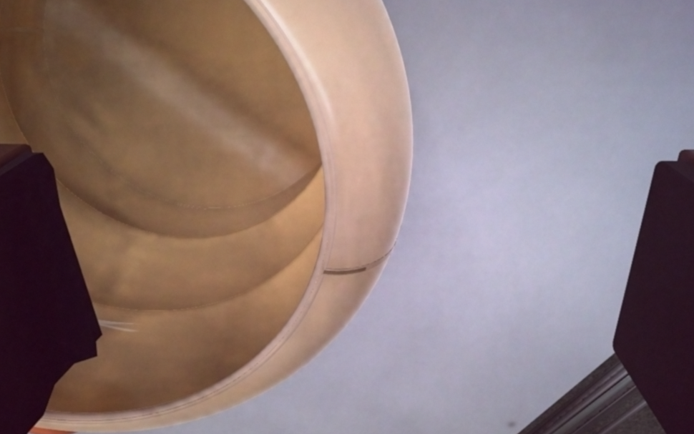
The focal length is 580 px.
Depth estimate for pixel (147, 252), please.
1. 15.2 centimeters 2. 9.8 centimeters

1. 15.2 centimeters

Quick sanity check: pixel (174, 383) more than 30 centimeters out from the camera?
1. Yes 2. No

2. No

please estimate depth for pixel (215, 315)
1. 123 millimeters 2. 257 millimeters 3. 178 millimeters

1. 123 millimeters

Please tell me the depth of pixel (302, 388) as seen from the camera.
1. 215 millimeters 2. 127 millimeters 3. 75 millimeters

1. 215 millimeters

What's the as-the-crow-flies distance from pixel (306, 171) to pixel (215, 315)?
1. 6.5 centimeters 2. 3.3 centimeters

1. 6.5 centimeters

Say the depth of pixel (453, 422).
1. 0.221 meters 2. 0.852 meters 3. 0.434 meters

1. 0.221 meters

